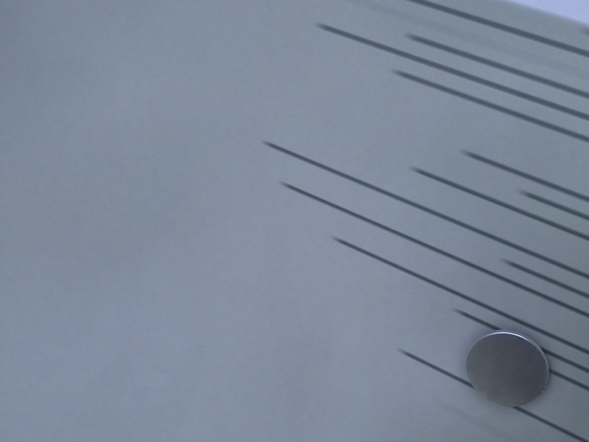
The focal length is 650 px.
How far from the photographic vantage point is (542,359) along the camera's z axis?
0.160 metres

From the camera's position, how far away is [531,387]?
16.2 cm

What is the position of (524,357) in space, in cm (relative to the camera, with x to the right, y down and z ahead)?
(5.7, 3.4, 16.2)

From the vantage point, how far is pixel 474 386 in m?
0.168

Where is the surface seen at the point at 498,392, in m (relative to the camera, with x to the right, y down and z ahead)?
(0.052, 0.044, 0.166)

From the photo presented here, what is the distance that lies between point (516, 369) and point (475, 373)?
0.033 feet

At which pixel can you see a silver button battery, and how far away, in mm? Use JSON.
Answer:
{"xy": [513, 369], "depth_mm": 163}

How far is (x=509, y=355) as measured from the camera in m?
0.163

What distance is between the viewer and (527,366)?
0.531 ft

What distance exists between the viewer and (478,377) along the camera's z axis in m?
0.167

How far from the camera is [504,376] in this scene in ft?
0.540
